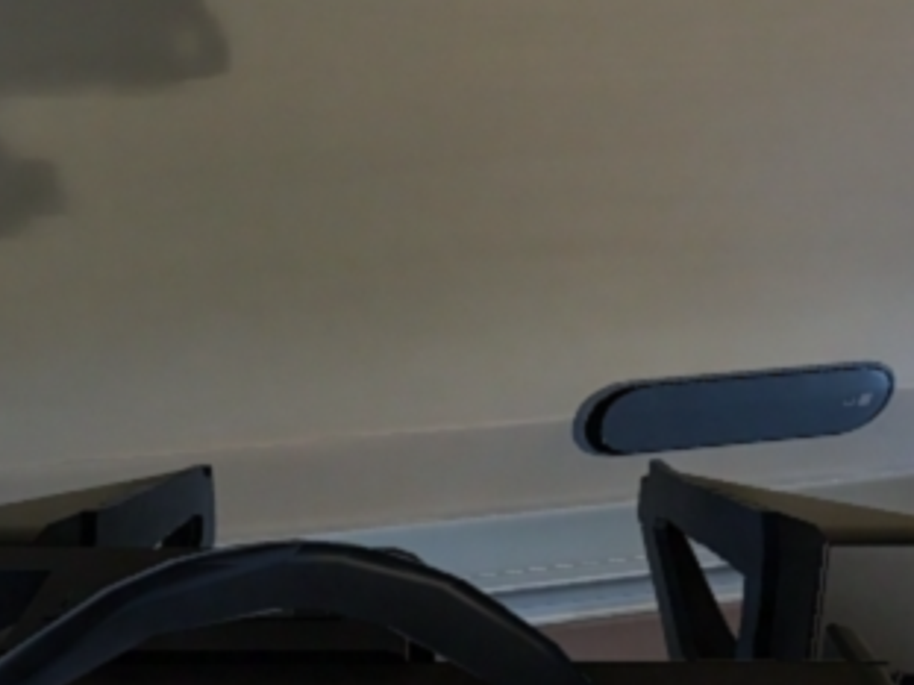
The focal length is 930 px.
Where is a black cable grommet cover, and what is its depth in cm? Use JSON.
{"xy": [697, 401], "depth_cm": 57.6}
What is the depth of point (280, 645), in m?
0.099
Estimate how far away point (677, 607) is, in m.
0.173
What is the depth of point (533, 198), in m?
0.469
